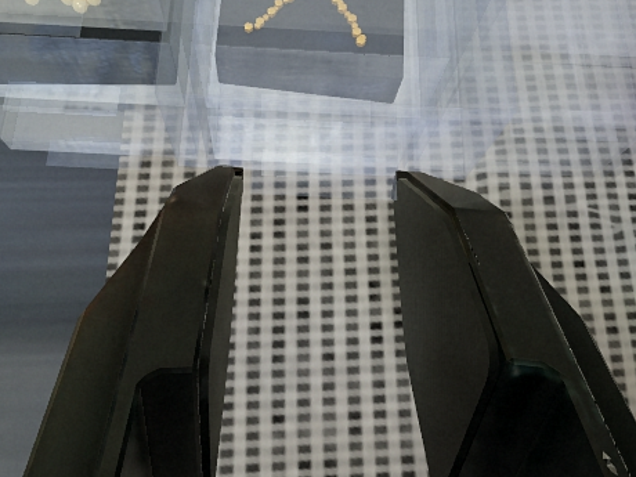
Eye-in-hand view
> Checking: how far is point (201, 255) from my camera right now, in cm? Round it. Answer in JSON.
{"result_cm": 7}
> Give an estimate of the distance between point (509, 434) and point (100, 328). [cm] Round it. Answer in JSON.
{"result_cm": 5}
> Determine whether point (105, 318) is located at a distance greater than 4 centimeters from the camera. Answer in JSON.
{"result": true}
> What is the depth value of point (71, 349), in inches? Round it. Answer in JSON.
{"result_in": 3}
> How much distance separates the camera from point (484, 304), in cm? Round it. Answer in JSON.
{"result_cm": 7}
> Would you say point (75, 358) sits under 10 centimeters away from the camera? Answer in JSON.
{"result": true}
